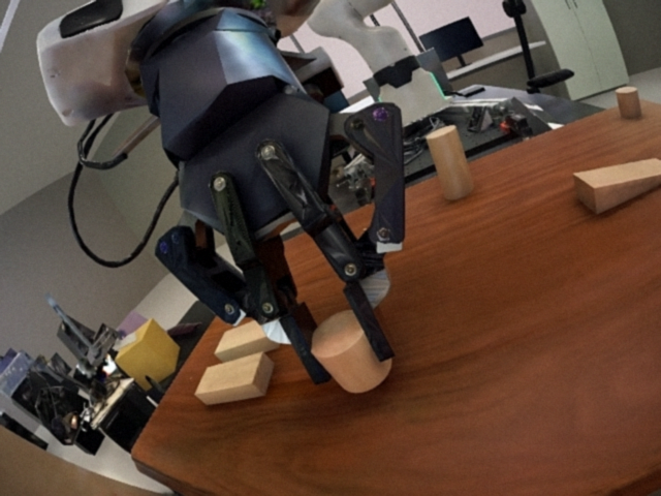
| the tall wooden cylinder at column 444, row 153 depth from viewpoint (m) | 0.25 |
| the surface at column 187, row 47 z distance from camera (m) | 0.10 |
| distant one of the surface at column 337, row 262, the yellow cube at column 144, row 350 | yellow cube at column 144, row 350 |
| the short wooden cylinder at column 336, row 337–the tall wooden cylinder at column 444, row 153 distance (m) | 0.20 |
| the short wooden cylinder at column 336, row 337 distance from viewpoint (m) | 0.13 |
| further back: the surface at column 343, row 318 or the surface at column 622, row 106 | surface at column 622, row 106 |
